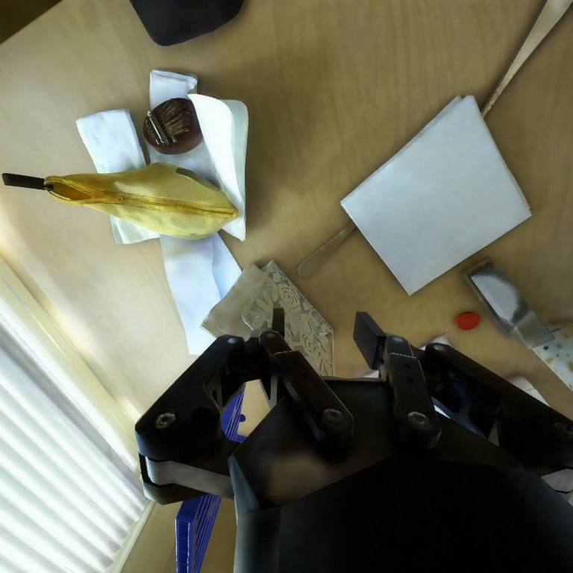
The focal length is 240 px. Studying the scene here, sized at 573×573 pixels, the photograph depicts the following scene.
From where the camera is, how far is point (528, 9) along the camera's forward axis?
0.229 m

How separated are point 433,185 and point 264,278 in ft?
0.754

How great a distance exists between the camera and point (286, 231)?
1.135ft

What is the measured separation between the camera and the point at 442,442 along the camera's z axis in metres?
0.071

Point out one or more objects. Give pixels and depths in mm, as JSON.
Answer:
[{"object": "brown kalimba", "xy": [172, 120], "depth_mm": 273}, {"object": "white napkin holder", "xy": [278, 276], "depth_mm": 349}, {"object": "silver utensil", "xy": [544, 24], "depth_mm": 227}]

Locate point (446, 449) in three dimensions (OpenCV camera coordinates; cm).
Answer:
(4.6, 4.7, 6.9)

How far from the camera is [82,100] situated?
30.8cm

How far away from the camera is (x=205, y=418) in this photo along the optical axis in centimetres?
7.6

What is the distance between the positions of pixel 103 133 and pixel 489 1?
0.437 metres

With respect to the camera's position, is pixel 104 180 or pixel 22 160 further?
pixel 22 160

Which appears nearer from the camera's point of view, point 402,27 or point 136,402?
point 402,27

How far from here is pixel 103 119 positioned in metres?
0.291

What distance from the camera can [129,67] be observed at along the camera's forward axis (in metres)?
0.287

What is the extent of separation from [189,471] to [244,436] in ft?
1.886

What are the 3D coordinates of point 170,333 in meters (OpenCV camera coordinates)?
(-0.220, 0.090, 0.454)

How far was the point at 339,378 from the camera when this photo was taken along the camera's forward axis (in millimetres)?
95

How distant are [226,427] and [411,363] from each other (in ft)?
0.939

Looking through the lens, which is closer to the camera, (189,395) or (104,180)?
(189,395)
